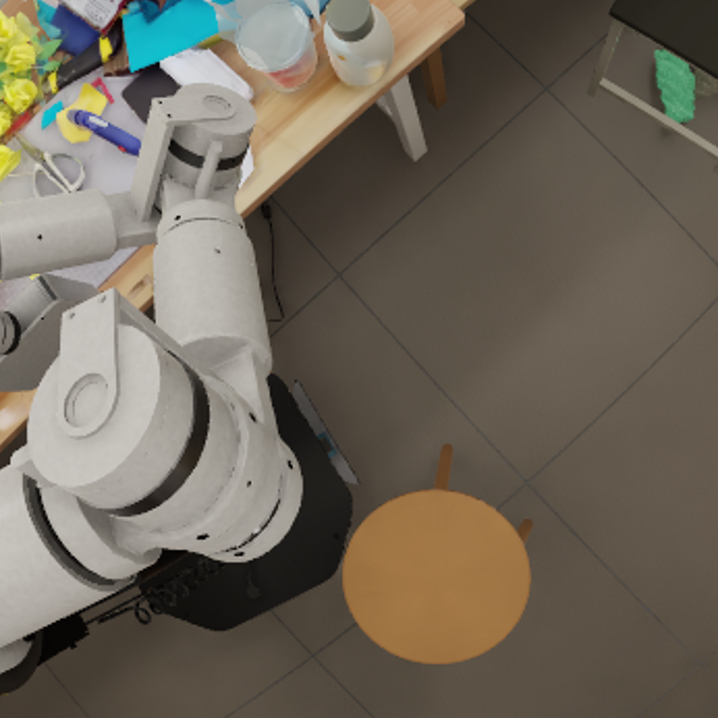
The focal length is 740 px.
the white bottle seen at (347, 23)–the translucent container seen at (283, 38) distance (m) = 0.1
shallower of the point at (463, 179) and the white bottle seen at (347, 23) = white bottle seen at (347, 23)
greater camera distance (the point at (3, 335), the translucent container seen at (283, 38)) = translucent container seen at (283, 38)
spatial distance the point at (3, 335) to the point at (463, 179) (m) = 1.2
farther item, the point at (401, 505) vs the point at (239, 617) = point at (239, 617)
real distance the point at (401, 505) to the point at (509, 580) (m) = 0.2
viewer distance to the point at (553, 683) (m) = 1.6
